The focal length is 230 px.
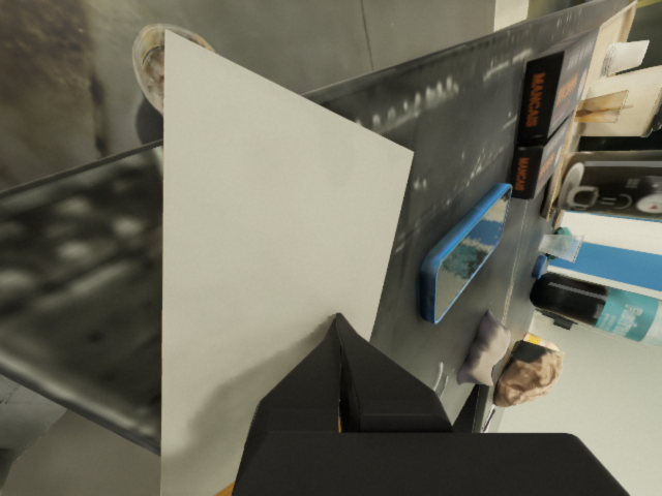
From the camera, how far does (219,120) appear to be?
0.07 m

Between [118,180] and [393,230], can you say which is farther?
[393,230]

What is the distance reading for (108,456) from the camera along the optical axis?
3.565 feet

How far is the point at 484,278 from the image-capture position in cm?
33.8

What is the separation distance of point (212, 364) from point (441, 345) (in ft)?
0.92

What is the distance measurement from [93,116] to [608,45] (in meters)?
1.36

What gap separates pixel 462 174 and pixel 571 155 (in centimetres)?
40.3

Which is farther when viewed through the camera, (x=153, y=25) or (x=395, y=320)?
(x=153, y=25)

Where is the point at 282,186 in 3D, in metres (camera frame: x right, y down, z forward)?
(-0.018, -0.023, 0.086)

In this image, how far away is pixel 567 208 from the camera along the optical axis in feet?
1.41

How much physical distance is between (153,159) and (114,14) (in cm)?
119.7

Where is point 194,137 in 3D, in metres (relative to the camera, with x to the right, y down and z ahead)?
(-0.038, -0.030, 0.065)

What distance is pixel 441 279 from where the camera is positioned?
0.615 ft

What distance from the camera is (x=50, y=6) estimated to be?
67.3cm

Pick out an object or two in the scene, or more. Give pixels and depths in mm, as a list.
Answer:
- crumpled brown paper bag [537,364]: 670 mm
- phone [455,268]: 203 mm

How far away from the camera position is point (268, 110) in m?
0.07

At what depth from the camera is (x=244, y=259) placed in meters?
0.08

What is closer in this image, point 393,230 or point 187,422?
point 187,422
